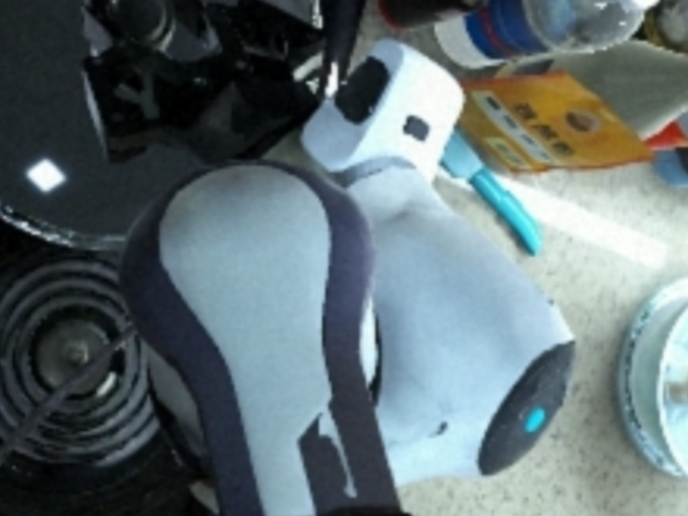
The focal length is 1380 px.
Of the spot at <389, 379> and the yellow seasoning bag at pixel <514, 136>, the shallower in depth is the spot at <389, 379>.
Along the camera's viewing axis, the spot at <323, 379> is 49.0 cm out.
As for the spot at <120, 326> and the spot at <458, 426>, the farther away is the spot at <120, 326>.
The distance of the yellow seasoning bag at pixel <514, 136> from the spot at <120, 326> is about 37.6 cm.
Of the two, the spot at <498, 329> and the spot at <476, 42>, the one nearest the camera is the spot at <498, 329>.
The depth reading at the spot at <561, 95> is 103.3 cm.
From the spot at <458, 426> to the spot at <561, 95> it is 50.3 cm.
